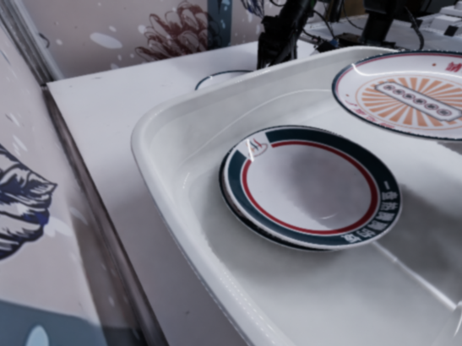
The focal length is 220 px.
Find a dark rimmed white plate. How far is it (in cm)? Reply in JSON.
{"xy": [355, 196], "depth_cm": 23.2}
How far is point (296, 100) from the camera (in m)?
0.353
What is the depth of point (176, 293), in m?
0.186
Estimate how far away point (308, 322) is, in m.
0.171
